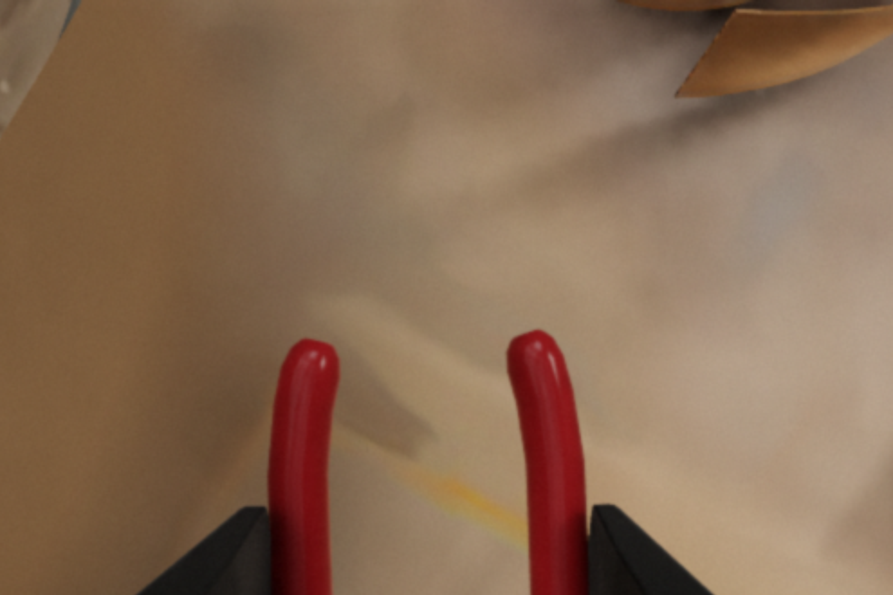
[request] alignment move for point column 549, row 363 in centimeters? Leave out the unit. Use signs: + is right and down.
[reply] (1.5, -2.1)
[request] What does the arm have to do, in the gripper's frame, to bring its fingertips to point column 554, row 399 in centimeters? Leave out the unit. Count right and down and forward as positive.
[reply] (1.6, -1.7, 0.7)
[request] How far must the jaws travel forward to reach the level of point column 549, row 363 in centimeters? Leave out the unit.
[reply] 0.9
